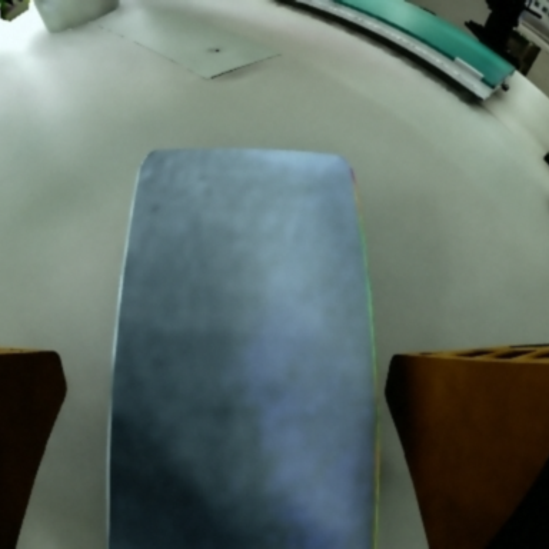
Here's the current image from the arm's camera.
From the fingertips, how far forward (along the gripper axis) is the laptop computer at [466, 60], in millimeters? 188 millimeters
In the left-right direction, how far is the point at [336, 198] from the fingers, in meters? Right 0.032 meters
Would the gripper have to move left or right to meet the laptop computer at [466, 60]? Right
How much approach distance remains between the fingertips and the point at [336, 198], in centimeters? 1.1 centimeters
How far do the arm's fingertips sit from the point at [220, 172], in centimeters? 5.6 centimeters
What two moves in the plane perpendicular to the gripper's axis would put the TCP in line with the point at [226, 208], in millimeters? Right 1 millimeter, up 44 millimeters
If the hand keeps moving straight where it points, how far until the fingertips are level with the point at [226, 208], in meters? 0.008 meters
